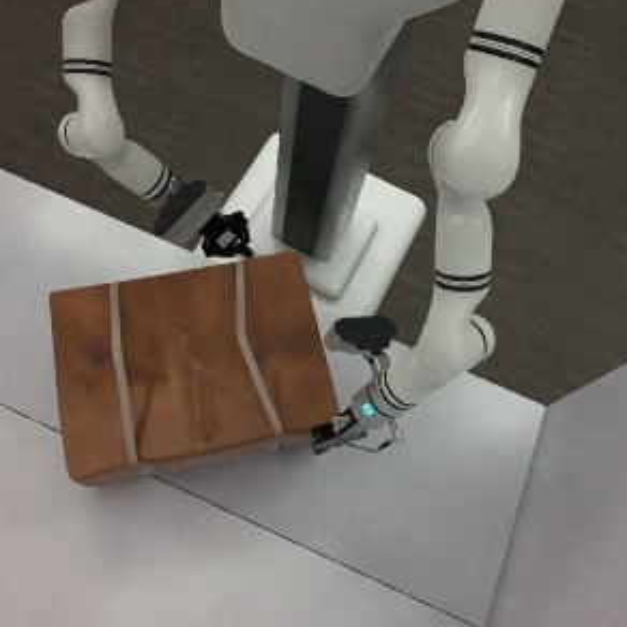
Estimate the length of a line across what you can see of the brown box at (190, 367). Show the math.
Physical span ≈ 29.1 cm
Edges: (174, 272), (207, 463)
Span in the image = √((207 - 174)² + (463 - 272)²) = 194 px
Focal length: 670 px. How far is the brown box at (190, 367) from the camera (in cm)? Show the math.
Distance from the camera = focal length × physical span / span in the image = 670 × 29.1 / 194 = 100.5 cm
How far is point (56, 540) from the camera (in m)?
1.01
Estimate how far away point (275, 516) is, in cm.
105.3
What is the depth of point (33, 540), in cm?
100.8
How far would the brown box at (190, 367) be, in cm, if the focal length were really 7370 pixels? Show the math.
Distance from the camera = focal length × physical span / span in the image = 7370 × 29.1 / 194 = 1105.5 cm
